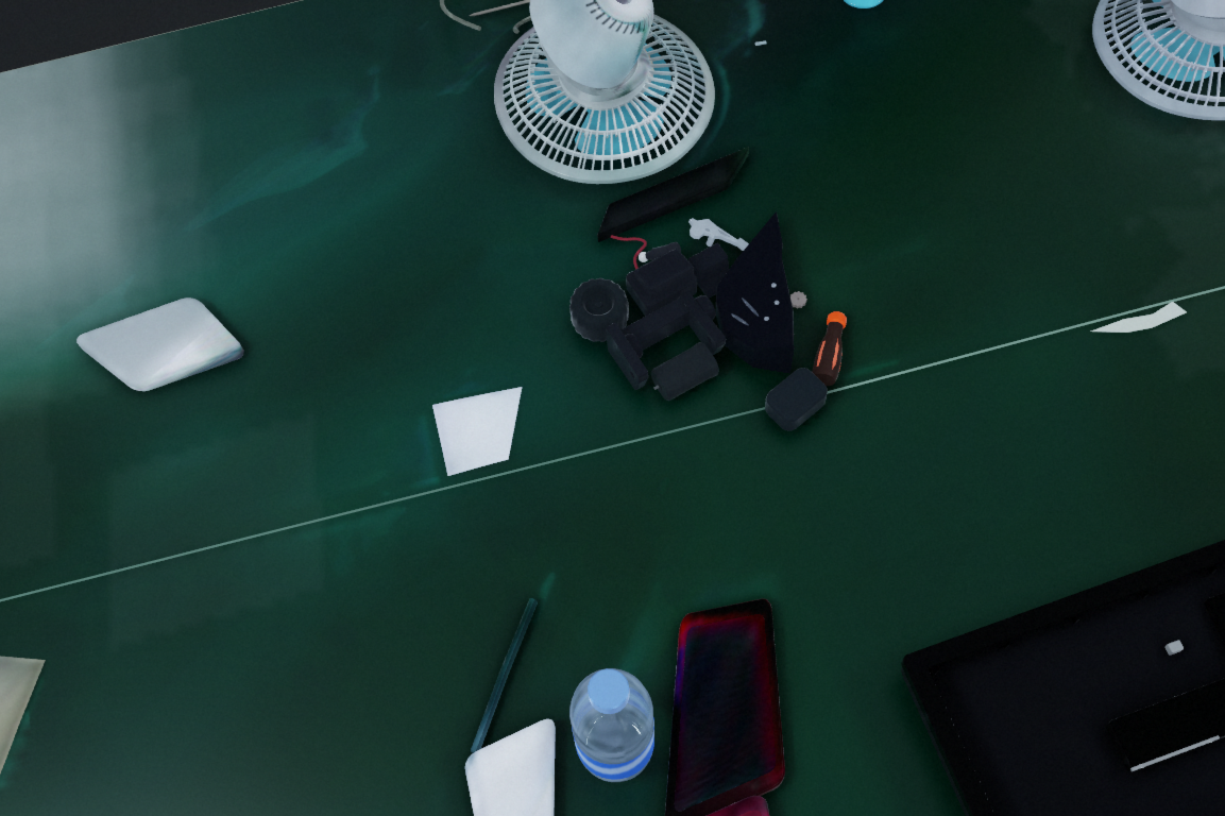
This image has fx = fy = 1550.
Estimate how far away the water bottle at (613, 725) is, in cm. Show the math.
True size ≈ 7.1 cm
Opposite edges: (571, 725), (654, 725)
Size in the image = 654 - 571 = 83 px
Distance = focal length · true size / size in the image = 1550 · 7.1 / 83 = 132.6 cm
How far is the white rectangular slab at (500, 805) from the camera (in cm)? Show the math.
True size ≈ 7.1 cm
Opposite edges: (471, 805), (553, 806)
Size in the image = √((553 - 471)² + (806 - 805)²) = 82 px
Distance = focal length · true size / size in the image = 1550 · 7.1 / 82 = 134.2 cm
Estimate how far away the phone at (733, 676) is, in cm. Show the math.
True size ≈ 18.4 cm
Opposite edges: (723, 807), (739, 603)
Size in the image = √((739 - 723)² + (807 - 603)²) = 205 px
Distance = focal length · true size / size in the image = 1550 · 18.4 / 205 = 139.1 cm
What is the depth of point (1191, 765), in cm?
132.4
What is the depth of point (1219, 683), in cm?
133.2
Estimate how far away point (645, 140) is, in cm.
154.7
